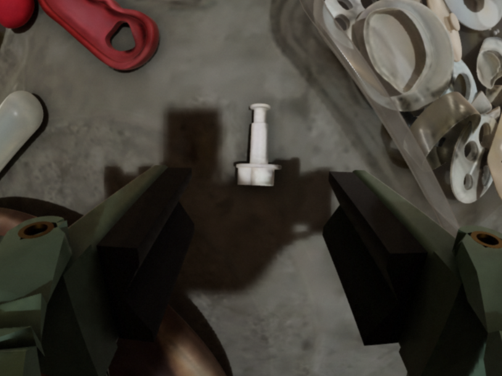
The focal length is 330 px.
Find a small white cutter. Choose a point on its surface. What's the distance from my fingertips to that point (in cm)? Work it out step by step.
Where the fingertips would meet: at (259, 201), depth ≈ 10.1 cm
Small white cutter: at (259, 155), depth ≈ 15.3 cm
Ahead = object depth - fingertip depth = 15.3 - 10.1 = 5.2 cm
Right of the fingertips ≈ 0.2 cm
Down from the fingertips ≈ -2.2 cm
Total distance = sqrt(ahead^2 + right^2 + down^2) = sqrt(5.2^2 + 0.2^2 + (-2.2)^2) = 5.6 cm
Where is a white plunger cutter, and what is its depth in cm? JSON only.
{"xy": [474, 0], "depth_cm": 12.7}
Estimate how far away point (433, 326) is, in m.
0.04
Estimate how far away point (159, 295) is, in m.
0.07
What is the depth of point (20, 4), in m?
0.13
